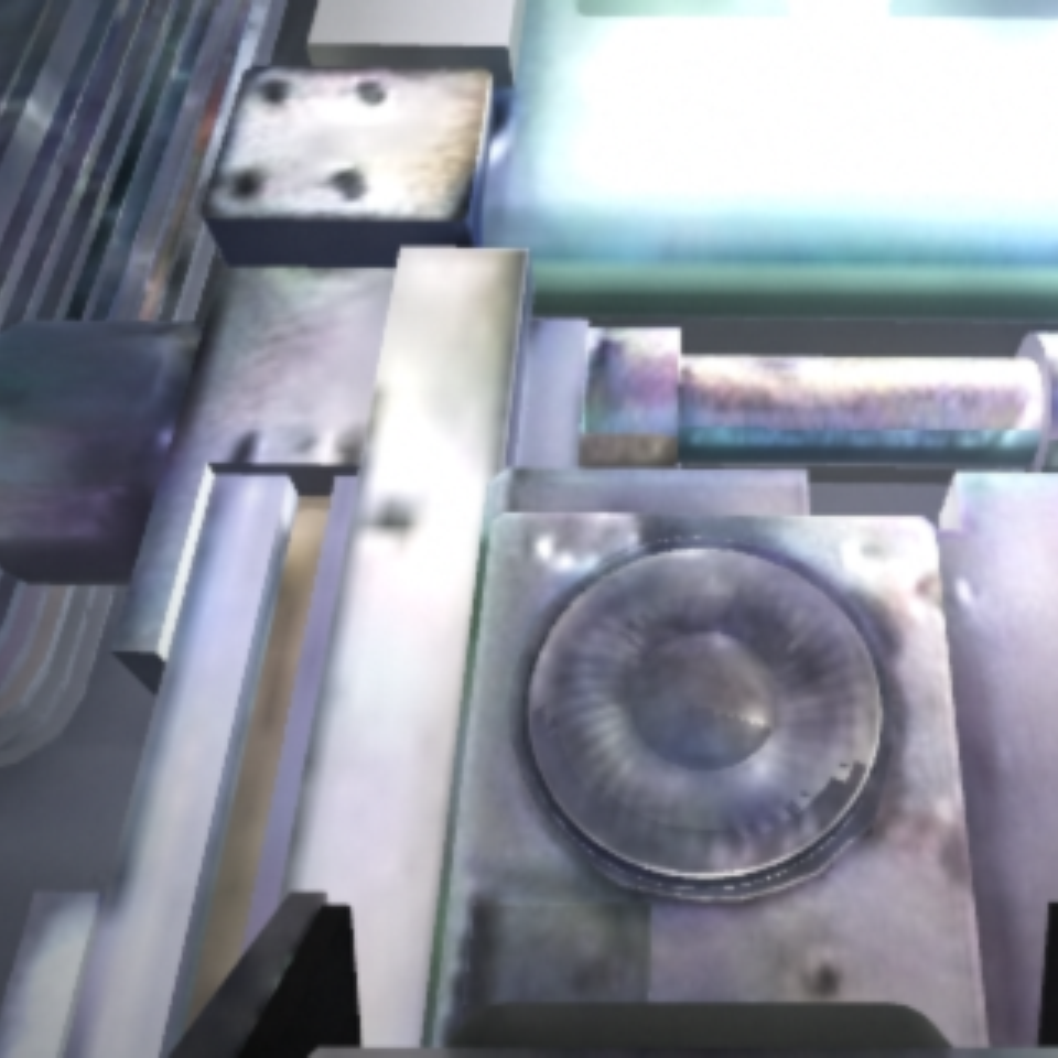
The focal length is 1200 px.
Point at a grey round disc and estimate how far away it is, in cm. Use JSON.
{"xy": [652, 735], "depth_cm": 15.0}
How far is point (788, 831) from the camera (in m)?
0.144
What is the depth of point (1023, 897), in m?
0.152
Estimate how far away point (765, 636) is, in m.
0.157
